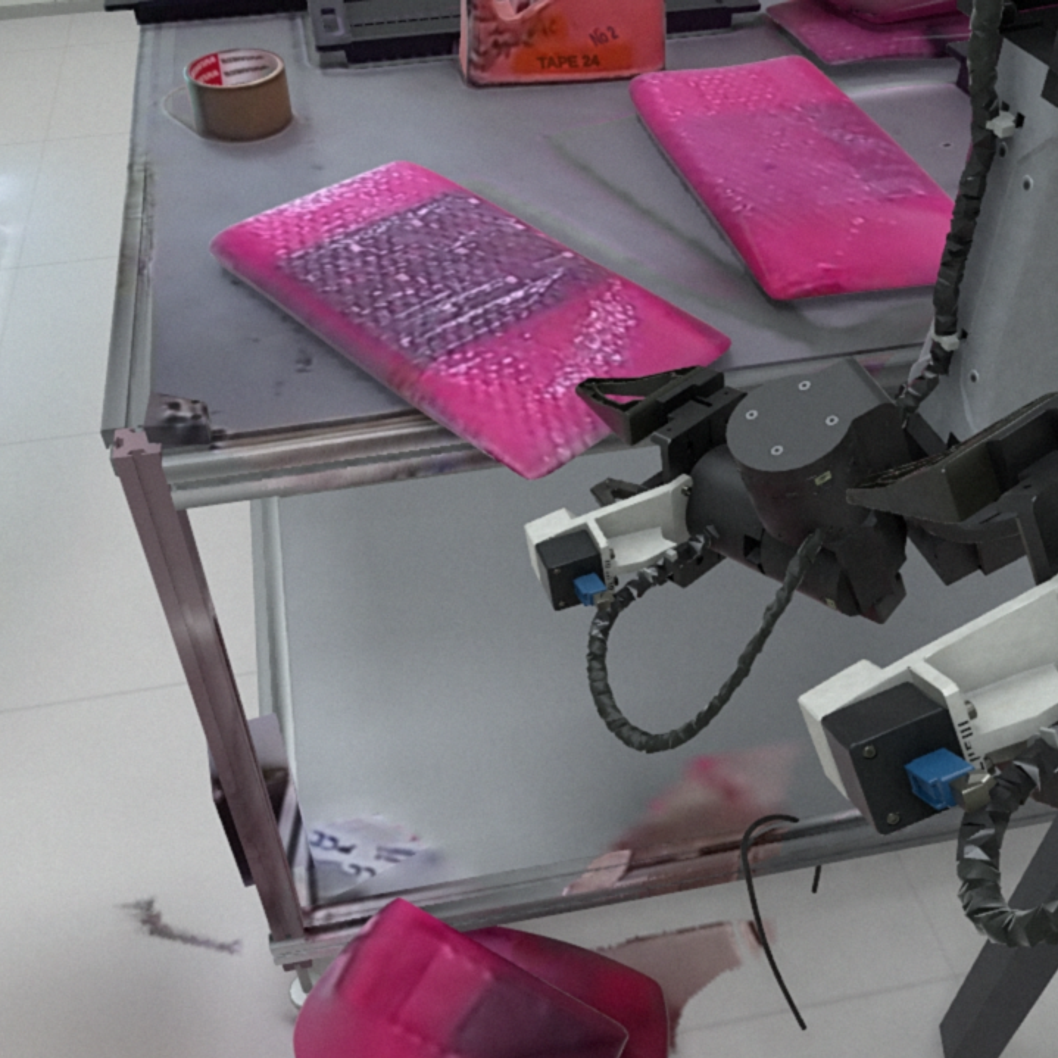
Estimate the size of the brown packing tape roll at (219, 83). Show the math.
True size ≈ 8.8 cm
Opposite edges: (190, 103), (288, 87)
Size in the image = sqrt((288 - 190)^2 + (103 - 87)^2) = 99 px
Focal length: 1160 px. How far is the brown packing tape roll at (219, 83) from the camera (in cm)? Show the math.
Depth = focal length * true size / size in the image = 1160 * 8.8 / 99 = 103.1 cm
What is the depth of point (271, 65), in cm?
107.1
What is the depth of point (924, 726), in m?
0.315
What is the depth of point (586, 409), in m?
0.725
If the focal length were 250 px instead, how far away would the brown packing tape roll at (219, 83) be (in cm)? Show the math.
Depth = focal length * true size / size in the image = 250 * 8.8 / 99 = 22.2 cm
